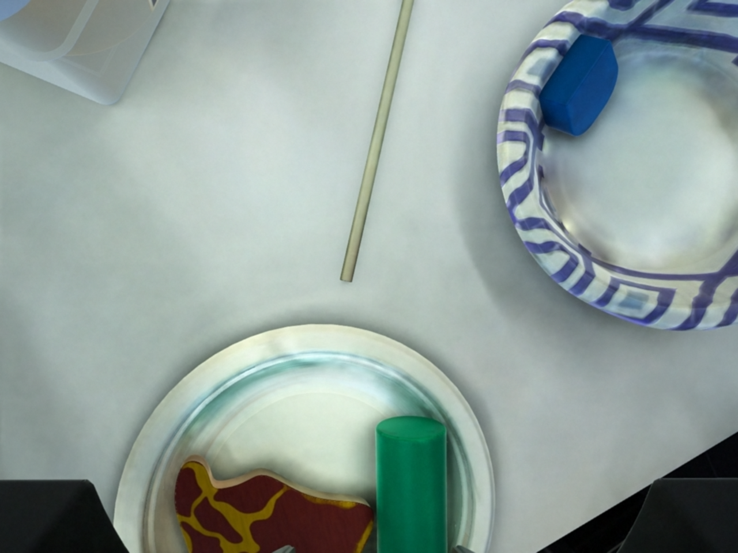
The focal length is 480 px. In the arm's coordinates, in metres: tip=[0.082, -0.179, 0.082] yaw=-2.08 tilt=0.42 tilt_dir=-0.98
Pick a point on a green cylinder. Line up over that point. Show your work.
Green cylinder: at (403, 510)
Where the gripper would land: (342, 471)
Gap right in the picture ≈ 0.020 m
Gap up in the picture ≈ -0.006 m
Picture right, in the arm's axes = (cos(yaw), sin(yaw)) = (cos(-2.08), sin(-2.08)) = (-0.487, -0.873)
Picture up, in the arm's axes = (-sin(yaw), cos(yaw)) = (0.873, -0.487)
Move = gap right × picture right + gap up × picture up = 0.020 × (-0.487, -0.873) + (-0.006) × (0.873, -0.487) = (-0.015, -0.015) m
Target = tip + move = (0.082, -0.179) + (-0.015, -0.015) = (0.067, -0.194) m
Length of the move = √((-0.015)² + (-0.015)²) = 0.021 m
Lined up to begin with (within 0.02 m)? 0.021 ≥ 0.02, so no
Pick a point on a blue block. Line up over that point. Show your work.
Blue block: at (593, 68)
Where the gripper would land: (342, 471)
Gap right in the picture ≈ 0.099 m
Gap up in the picture ≈ 0.166 m
Picture right, in the arm's axes = (cos(yaw), sin(yaw)) = (cos(-2.08), sin(-2.08)) = (-0.487, -0.873)
Picture up, in the arm's axes = (-sin(yaw), cos(yaw)) = (0.873, -0.487)
Move = gap right × picture right + gap up × picture up = 0.099 × (-0.487, -0.873) + 0.166 × (0.873, -0.487) = (0.097, -0.167) m
Target = tip + move = (0.082, -0.179) + (0.097, -0.167) = (0.179, -0.346) m
Length of the move = √(0.097² + (-0.167)²) = 0.193 m
Lined up to begin with (within 0.02 m)? 0.193 ≥ 0.02, so no
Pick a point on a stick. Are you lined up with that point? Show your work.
Stick: at (362, 203)
Where the gripper would land: (342, 471)
Gap right in the picture ≈ 0.009 m
Gap up in the picture ≈ 0.116 m
Picture right, in the arm's axes = (cos(yaw), sin(yaw)) = (cos(-2.08), sin(-2.08)) = (-0.487, -0.873)
Picture up, in the arm's axes = (-sin(yaw), cos(yaw)) = (0.873, -0.487)
Move = gap right × picture right + gap up × picture up = 0.009 × (-0.487, -0.873) + 0.116 × (0.873, -0.487) = (0.097, -0.064) m
Target = tip + move = (0.082, -0.179) + (0.097, -0.064) = (0.179, -0.243) m
Length of the move = √(0.097² + (-0.064)²) = 0.116 m
Lined up (within 0.02 m)? 0.116 ≥ 0.02, so no
